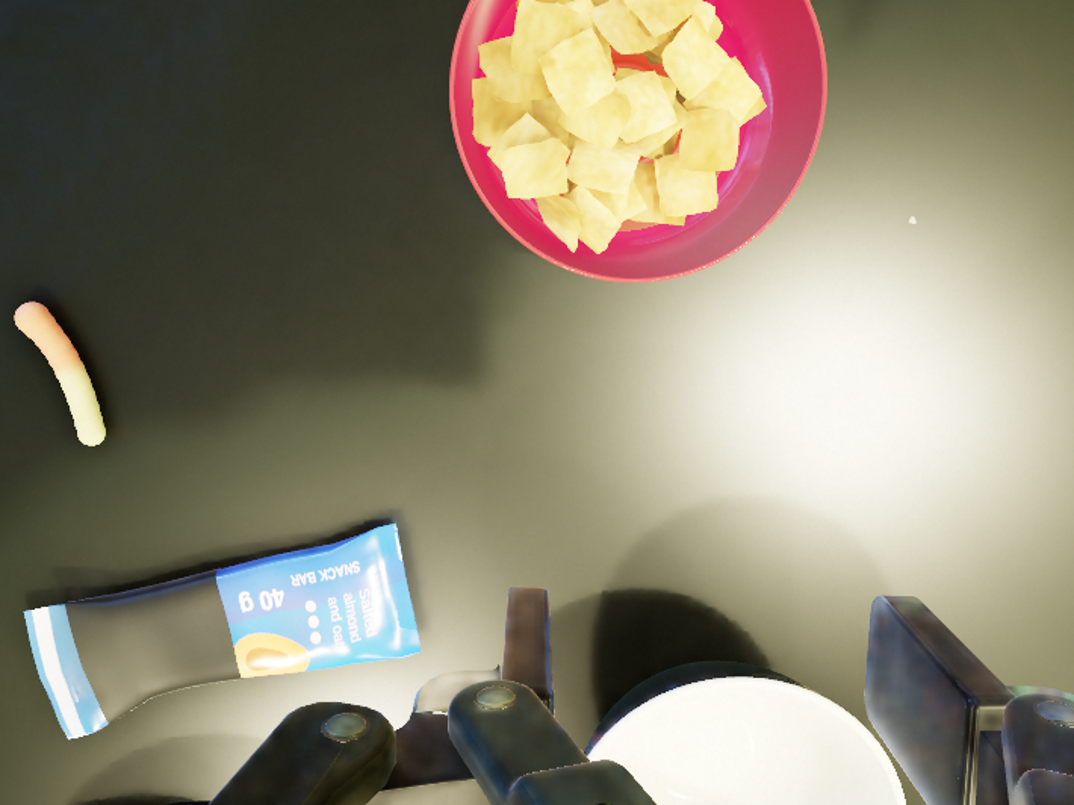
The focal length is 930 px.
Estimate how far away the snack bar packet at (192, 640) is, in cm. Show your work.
Physical size ≈ 13.9 cm
Edges: (39, 677), (408, 589)
Size in pixels = sqrt((408 - 39)^2 + (677 - 589)^2) = 379 px
Distance from the camera = focal length * physical size / size in pixels = 930 * 13.9 / 379 = 34.1 cm
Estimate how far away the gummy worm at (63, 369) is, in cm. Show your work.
Physical size ≈ 5.6 cm
Edges: (26, 302), (102, 440)
Size in pixels = sqrt((102 - 26)^2 + (440 - 302)^2) = 158 px
Distance from the camera = focal length * physical size / size in pixels = 930 * 5.6 / 158 = 33.0 cm
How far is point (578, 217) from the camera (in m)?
0.31
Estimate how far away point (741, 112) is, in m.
0.32
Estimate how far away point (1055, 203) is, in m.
0.34
